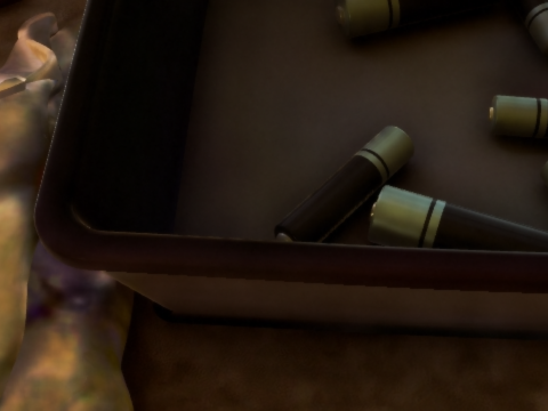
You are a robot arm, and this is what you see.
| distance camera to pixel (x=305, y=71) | 0.245 m |
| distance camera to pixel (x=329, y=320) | 0.202 m |
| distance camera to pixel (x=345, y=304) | 0.183 m |
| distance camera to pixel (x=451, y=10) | 0.250 m |
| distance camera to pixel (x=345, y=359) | 0.200 m |
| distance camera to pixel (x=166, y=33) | 0.227 m |
